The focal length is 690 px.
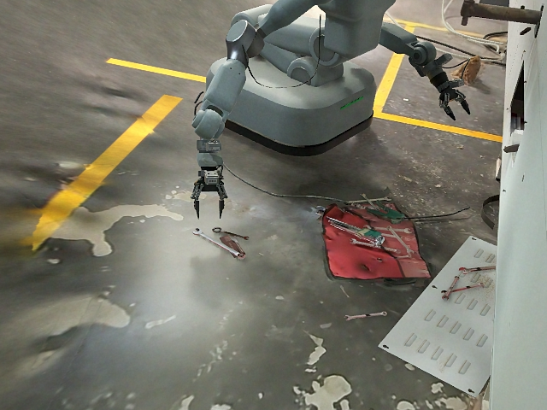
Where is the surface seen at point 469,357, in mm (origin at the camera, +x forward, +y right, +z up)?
(1901, 538, -418)

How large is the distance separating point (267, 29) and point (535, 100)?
2.946ft

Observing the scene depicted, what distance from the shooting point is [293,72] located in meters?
2.716

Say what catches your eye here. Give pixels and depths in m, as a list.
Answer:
- large silver combination wrench (200, 231): 2.283 m
- red tool roll (346, 265): 2.198 m
- white vented panel (442, 348): 1.917 m

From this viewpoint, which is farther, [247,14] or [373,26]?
[247,14]

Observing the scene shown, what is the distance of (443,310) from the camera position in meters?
2.054

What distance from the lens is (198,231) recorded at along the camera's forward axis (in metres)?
2.283

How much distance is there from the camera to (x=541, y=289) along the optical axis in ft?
4.314

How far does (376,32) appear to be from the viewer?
2.574m

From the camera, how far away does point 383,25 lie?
9.116 feet

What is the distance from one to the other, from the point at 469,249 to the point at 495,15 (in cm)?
82.4

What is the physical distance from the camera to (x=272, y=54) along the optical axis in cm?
277.1

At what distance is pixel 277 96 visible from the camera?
102.86 inches

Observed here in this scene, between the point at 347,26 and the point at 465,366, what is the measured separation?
1.256 m

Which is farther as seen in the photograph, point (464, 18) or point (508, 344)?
point (464, 18)

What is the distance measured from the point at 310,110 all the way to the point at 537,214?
118.0 centimetres

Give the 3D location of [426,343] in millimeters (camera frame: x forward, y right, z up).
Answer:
(1927, 424, -386)

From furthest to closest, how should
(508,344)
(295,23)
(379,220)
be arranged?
1. (295,23)
2. (379,220)
3. (508,344)
